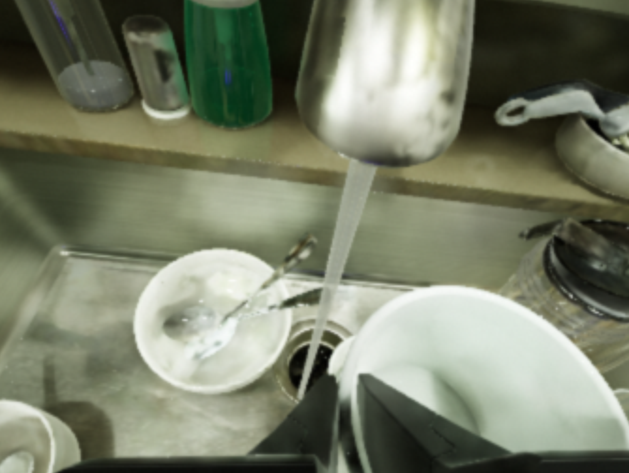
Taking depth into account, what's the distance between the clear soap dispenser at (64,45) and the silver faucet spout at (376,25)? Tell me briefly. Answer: I get 12.5 inches.
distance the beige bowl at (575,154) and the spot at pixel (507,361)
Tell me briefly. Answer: That's roughly 12.0 inches.
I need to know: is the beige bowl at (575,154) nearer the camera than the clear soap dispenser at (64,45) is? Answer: No
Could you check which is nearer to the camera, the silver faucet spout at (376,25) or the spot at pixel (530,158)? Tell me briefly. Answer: The closer one is the silver faucet spout at (376,25).
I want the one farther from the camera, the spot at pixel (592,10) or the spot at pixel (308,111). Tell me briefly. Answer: the spot at pixel (592,10)
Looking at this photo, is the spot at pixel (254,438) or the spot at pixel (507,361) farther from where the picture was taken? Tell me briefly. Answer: The spot at pixel (254,438) sits farther back.
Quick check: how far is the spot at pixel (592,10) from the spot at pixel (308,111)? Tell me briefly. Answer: Around 16.8 inches, point to point.
